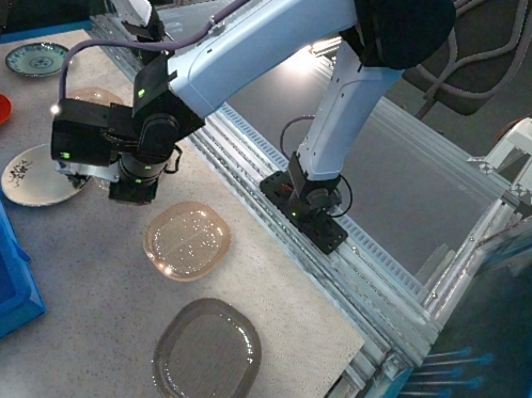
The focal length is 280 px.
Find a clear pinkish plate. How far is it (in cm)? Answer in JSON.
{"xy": [172, 247], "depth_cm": 49.2}
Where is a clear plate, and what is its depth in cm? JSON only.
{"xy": [203, 388], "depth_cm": 38.1}
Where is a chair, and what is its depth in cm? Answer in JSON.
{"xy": [471, 50], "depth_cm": 132.6}
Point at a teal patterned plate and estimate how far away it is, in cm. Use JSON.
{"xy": [48, 52], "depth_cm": 75.9}
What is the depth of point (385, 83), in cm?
30.3
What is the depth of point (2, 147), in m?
0.565
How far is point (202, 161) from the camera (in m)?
0.622
